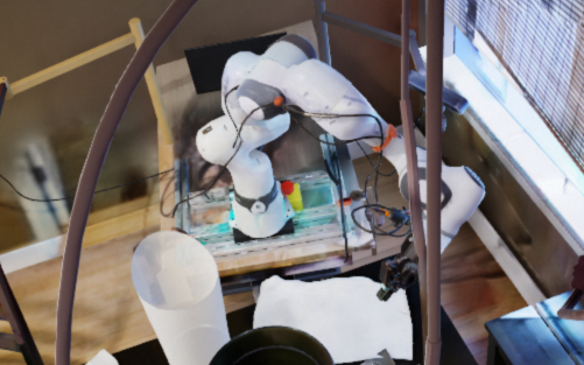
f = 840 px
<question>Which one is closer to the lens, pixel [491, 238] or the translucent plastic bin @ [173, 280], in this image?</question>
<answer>It looks like the translucent plastic bin @ [173, 280] is nearer.</answer>
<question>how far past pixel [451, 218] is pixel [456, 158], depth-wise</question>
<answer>Something like 5.3 feet.</answer>
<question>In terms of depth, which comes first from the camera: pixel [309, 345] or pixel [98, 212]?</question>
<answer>Pixel [309, 345].</answer>
